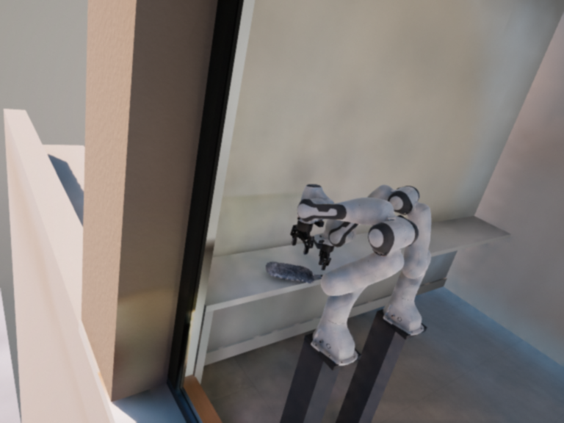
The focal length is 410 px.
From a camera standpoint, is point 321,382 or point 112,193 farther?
point 321,382

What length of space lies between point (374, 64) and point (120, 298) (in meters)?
1.916

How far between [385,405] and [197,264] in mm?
1900

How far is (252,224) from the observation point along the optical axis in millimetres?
2480

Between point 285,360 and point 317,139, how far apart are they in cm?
163.3

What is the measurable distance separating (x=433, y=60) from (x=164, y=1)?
2071 millimetres

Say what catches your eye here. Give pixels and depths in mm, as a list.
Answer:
- grey duster [287,273]: 2321 mm

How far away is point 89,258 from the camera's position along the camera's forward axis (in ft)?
6.710

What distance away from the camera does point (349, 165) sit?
2.756 metres

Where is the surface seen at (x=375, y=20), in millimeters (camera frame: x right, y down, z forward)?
(533, -1089, 2330)

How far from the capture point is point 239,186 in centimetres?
229.7

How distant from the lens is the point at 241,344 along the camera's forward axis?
2928 mm

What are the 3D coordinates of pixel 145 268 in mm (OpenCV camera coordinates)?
(-564, 234, 1686)

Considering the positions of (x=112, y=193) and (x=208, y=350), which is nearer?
(x=112, y=193)

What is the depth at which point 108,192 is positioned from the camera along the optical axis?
1663 millimetres

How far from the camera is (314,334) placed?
184.7 centimetres

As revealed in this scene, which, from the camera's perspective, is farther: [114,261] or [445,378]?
[445,378]

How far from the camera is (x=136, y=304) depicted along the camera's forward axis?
1.741 metres
